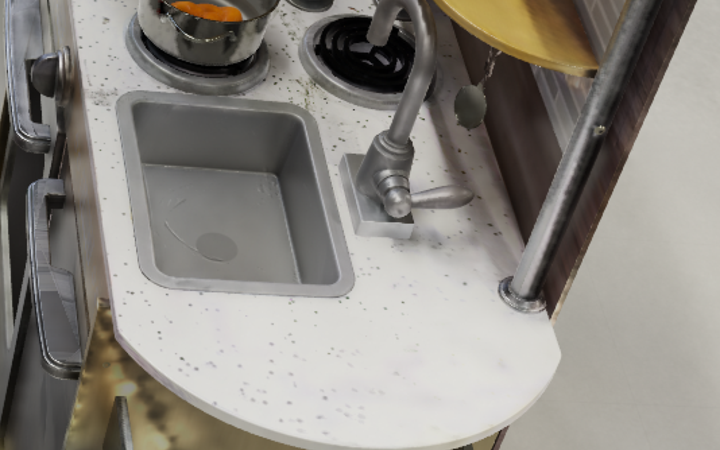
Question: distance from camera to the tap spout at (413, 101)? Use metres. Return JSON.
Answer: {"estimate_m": 1.9}

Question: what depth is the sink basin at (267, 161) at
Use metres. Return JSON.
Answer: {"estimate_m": 2.0}

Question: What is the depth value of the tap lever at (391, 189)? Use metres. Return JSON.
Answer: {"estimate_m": 1.9}

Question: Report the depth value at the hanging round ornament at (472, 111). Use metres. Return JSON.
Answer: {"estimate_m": 1.9}

